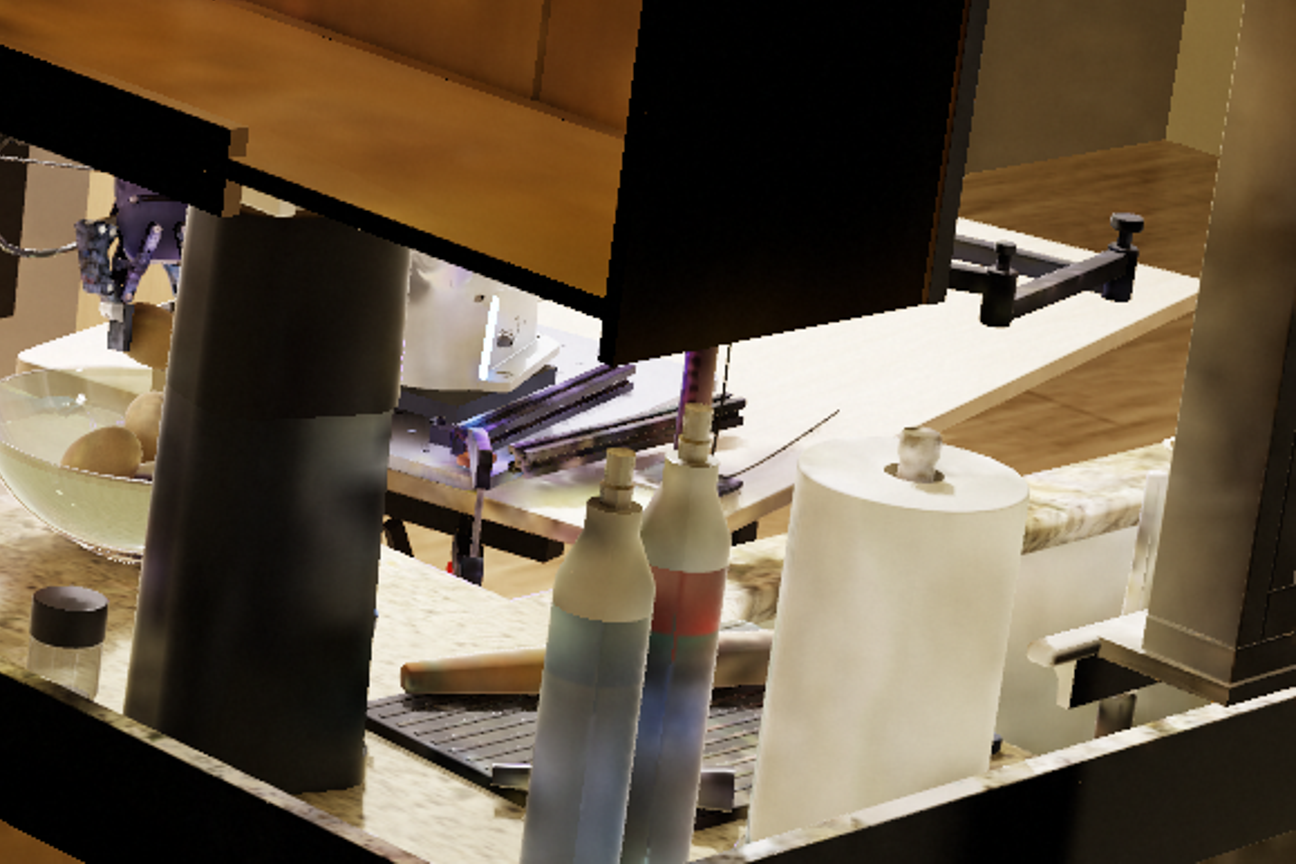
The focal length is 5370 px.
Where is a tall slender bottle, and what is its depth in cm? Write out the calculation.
Position in the image: (578, 737)
Endpoints: (546, 652), (644, 664)
Span in pixels = √((644 − 546)² + (664 − 652)²) = 99 px
Actual span ≈ 6.2 cm
Depth = focal length × actual span / span in pixels = 5370 × 6.2 / 99 = 336.3 cm
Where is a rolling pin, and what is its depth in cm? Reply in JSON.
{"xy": [498, 672], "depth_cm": 396.2}
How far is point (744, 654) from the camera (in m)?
4.030
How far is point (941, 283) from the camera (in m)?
3.429
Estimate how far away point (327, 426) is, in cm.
370.1
